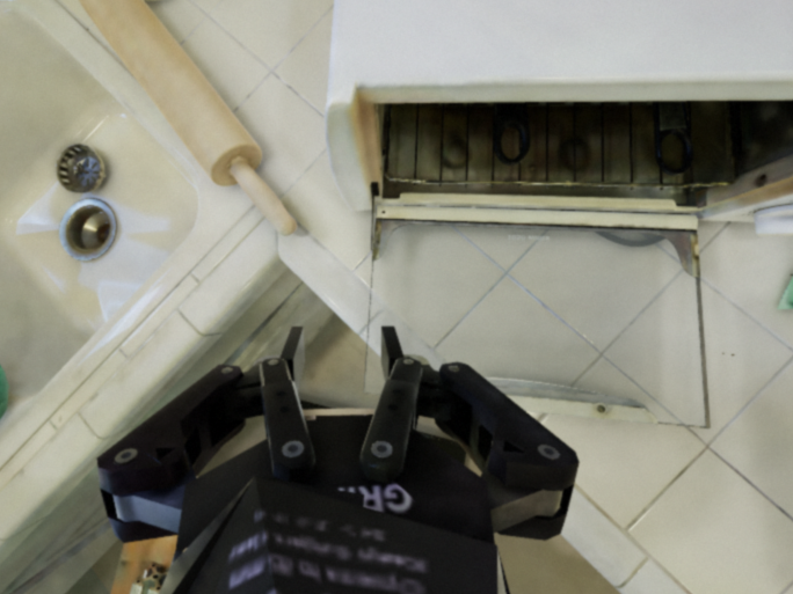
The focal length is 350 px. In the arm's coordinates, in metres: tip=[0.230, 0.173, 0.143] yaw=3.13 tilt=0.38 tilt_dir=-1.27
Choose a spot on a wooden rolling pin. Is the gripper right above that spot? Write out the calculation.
Wooden rolling pin: pixel (128, 14)
Spot straight below the gripper: (363, 329)
Error right in the image ≈ -0.235 m
Error up in the image ≈ 0.322 m
Image right, in the arm's axes = (cos(yaw), sin(yaw)) = (cos(3.13), sin(3.13)) = (-1.000, 0.012)
Image up, in the arm's axes = (-sin(yaw), cos(yaw)) = (-0.012, -1.000)
Move = error right × image right + error up × image up = -0.235 × (-1.000, 0.012) + 0.322 × (-0.012, -1.000) = (0.231, -0.325) m
Target = tip + move = (0.230, 0.173) + (0.231, -0.325) = (0.461, -0.152) m
Distance to move = √(0.231² + (-0.325)²) = 0.399 m
Lined up (within 0.02 m)? 0.399 ≥ 0.02, so no
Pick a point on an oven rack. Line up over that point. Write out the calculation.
Oven rack: pixel (450, 182)
Spot straight below the gripper: (363, 329)
Error right in the image ≈ 0.078 m
Error up in the image ≈ 0.122 m
Image right, in the arm's axes = (cos(yaw), sin(yaw)) = (cos(3.13), sin(3.13)) = (-1.000, 0.012)
Image up, in the arm's axes = (-sin(yaw), cos(yaw)) = (-0.012, -1.000)
Move = error right × image right + error up × image up = 0.078 × (-1.000, 0.012) + 0.122 × (-0.012, -1.000) = (-0.079, -0.121) m
Target = tip + move = (0.230, 0.173) + (-0.079, -0.121) = (0.151, 0.052) m
Distance to move = √((-0.079)² + (-0.121)²) = 0.145 m
Lined up before moving (within 0.02 m)? 0.145 ≥ 0.02, so no
